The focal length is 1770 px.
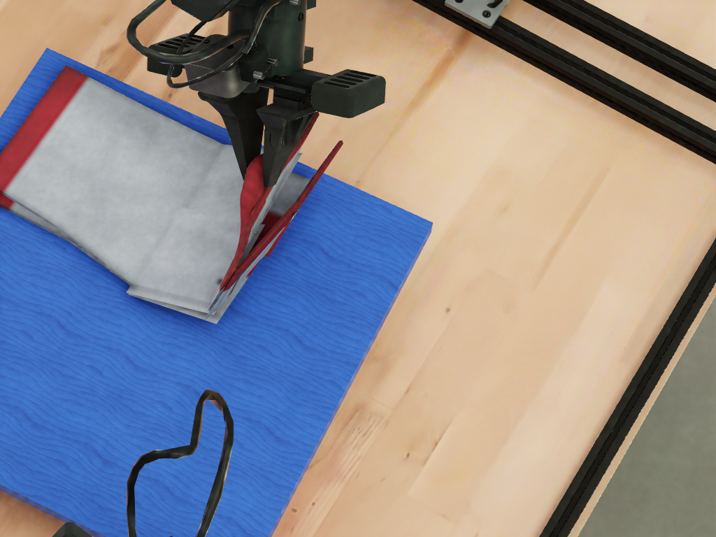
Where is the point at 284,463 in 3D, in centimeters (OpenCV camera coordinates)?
(-5.8, 15.3, 139.6)

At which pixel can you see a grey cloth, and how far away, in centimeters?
(189, 248), 144.1 centimeters

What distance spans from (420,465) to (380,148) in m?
0.302

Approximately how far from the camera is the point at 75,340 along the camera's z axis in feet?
4.695

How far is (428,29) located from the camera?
1.666m

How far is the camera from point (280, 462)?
1396mm

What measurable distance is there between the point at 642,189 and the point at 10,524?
630 mm

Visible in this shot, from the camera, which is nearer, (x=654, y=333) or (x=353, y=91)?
(x=353, y=91)

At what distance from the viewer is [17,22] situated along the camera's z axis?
165.0 cm

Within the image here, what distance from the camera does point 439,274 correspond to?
1.561 metres

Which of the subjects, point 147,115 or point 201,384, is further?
point 147,115

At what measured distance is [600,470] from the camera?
4.824 ft

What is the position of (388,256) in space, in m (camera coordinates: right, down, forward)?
(0.025, -0.010, 1.475)

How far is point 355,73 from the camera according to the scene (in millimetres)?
1293

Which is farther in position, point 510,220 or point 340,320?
point 510,220

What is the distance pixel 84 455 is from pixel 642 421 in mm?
472

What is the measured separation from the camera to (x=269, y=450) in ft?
4.591

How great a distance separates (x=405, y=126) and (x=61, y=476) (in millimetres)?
466
